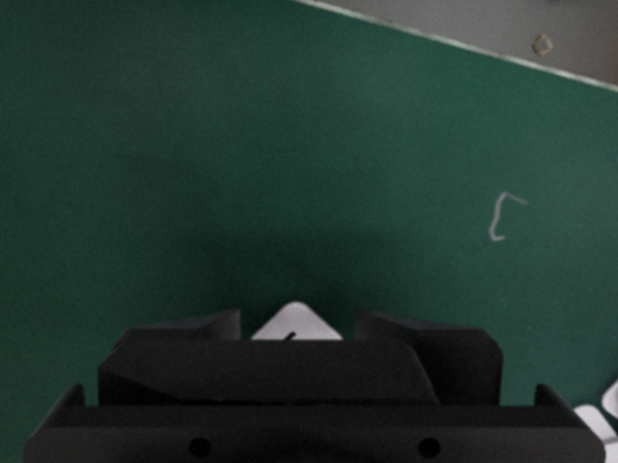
1. Is it the spot at pixel (409, 448) or the spot at pixel (203, 73) that's closer to the camera? Reply in plain English.
For the spot at pixel (409, 448) versus the spot at pixel (203, 73), closer to the camera is the spot at pixel (409, 448).
2. With the spot at pixel (294, 386) as zero, what's the depth of the spot at pixel (241, 86)? Reply in plain English.
The difference in camera distance, the spot at pixel (241, 86) minus the spot at pixel (294, 386), is 2.6 inches.
3. Looking at this photo, would you say the spot at pixel (24, 434) is nearer to the camera than the spot at pixel (217, 115)? (yes/no)
No.
4. dist the spot at pixel (241, 86) to the spot at pixel (203, 73)? Reply in plain English.
The distance from the spot at pixel (241, 86) to the spot at pixel (203, 73) is 0.6 inches.
5. The spot at pixel (409, 448) is how far from the spot at pixel (331, 117)? Reply in plain English.
In the real scene, the spot at pixel (331, 117) and the spot at pixel (409, 448) are separated by 4.5 inches, point to point.
6. From where this photo was taken, how far away is the spot at pixel (331, 117)? Reply in plain English.
The spot at pixel (331, 117) has a depth from the camera of 6.7 inches.
